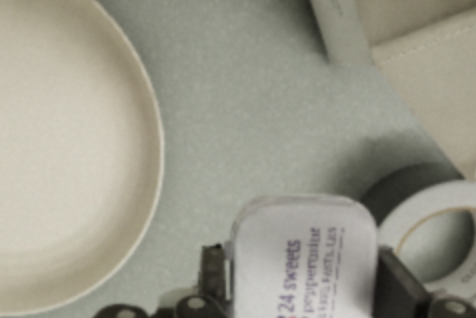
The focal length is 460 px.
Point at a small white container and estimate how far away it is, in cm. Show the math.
Pixel: (287, 303)
Endpoints: (230, 278), (376, 278)
Span in the image = 376 - 230 = 146 px
Real span ~ 4.9 cm
Depth = focal length * real span / span in the image = 460 * 4.9 / 146 = 15.4 cm
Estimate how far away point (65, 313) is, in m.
0.37
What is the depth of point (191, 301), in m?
0.12
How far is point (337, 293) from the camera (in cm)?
15.5
